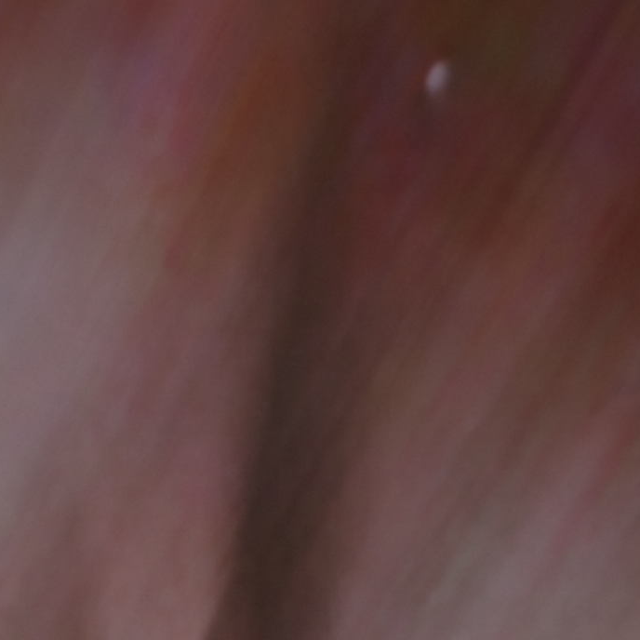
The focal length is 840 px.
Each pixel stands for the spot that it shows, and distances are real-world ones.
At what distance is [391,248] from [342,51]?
2.9 centimetres

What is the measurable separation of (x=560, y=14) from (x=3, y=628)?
126 mm

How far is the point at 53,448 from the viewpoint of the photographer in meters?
0.127

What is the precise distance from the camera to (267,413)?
128 millimetres

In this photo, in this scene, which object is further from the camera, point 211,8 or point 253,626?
point 253,626

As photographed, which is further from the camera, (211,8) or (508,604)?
(508,604)

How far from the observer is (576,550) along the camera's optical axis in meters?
0.138

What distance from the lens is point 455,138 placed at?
12.2 centimetres

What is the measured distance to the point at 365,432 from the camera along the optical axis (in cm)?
13.0

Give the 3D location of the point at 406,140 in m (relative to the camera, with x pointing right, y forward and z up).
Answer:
(0.012, 0.121, 0.026)

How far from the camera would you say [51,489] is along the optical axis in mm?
128

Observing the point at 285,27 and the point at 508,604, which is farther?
the point at 508,604

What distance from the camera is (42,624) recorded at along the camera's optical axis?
133 mm

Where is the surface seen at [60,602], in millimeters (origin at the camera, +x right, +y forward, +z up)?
(-41, 132, -45)

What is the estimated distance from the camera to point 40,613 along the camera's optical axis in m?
0.132

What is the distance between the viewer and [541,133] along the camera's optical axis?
0.123 m

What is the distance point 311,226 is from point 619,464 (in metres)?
0.062

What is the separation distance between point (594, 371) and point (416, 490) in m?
0.033

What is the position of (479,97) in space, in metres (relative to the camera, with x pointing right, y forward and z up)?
(0.023, 0.121, 0.032)

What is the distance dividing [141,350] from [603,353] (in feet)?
0.232
